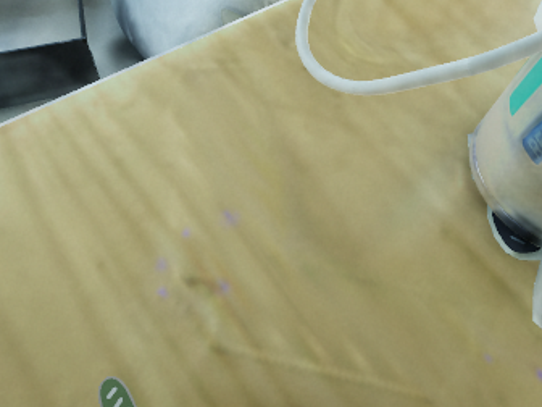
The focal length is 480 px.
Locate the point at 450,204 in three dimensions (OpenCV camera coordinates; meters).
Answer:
(0.071, -0.001, 0.190)

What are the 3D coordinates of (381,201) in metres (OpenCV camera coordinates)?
(0.043, -0.002, 0.186)

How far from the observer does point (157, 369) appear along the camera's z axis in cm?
15.1

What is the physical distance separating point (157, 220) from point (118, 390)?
0.054 m

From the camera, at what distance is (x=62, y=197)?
0.549ft

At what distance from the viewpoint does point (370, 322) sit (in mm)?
166

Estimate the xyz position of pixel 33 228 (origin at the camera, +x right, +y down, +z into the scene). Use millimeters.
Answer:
(-80, 7, 162)

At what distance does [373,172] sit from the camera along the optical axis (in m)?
0.191

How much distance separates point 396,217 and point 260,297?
0.061 meters

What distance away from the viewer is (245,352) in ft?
0.514

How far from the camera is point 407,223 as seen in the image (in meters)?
0.184

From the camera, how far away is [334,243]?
0.577 feet

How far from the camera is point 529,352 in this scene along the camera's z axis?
17.1 centimetres

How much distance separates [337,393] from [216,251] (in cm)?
5.9

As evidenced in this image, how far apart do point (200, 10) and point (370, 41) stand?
2.063 ft

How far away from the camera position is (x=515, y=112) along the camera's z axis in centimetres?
16.3
